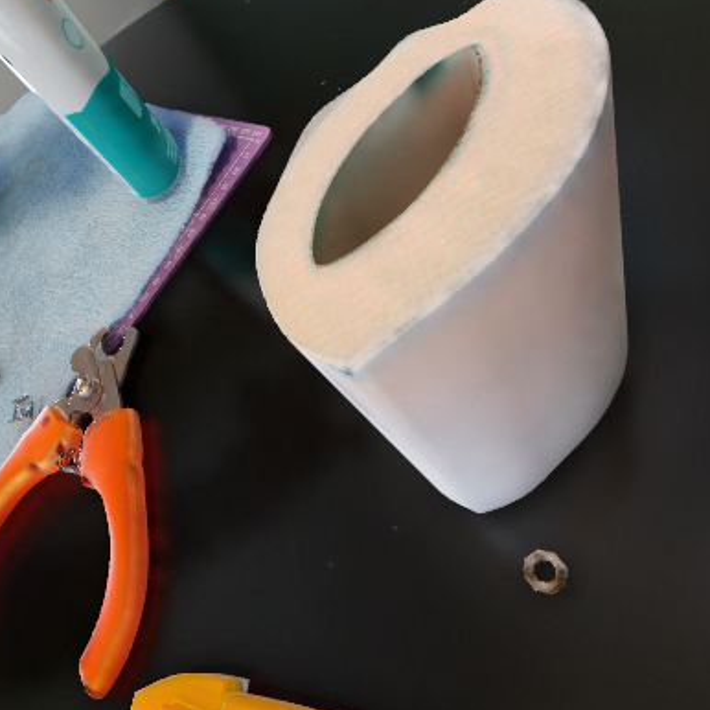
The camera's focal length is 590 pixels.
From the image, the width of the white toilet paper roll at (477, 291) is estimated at 64mm.
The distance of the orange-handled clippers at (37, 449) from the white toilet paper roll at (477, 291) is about 217mm.
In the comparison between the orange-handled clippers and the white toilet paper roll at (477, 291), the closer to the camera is the white toilet paper roll.
